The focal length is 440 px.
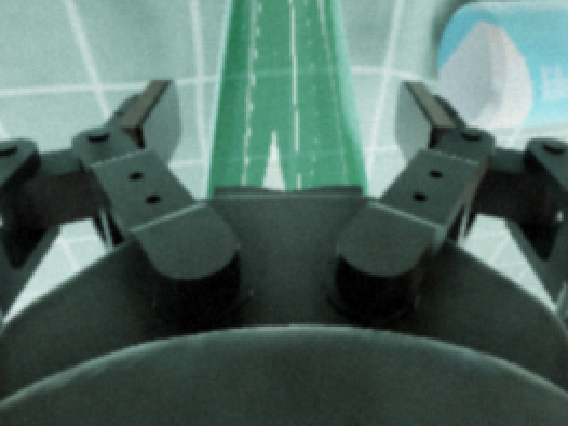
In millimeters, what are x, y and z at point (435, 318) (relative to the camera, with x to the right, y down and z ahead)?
(22, 14, 66)

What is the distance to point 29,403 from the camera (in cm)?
3.4

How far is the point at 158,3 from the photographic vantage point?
0.14 meters

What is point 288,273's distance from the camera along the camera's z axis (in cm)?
7.4

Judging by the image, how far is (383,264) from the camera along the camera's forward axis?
0.206ft

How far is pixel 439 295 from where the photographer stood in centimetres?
7.0

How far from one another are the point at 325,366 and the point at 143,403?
0.037 ft

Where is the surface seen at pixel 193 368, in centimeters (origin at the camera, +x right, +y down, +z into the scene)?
(-0.6, 0.9, 3.1)

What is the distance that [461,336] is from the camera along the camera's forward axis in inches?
2.52

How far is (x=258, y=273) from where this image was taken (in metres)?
0.07

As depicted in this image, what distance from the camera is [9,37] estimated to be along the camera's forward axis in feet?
0.48

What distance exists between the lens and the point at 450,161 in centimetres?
8.8

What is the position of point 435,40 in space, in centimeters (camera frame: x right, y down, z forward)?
(6.2, -7.1, 16.6)
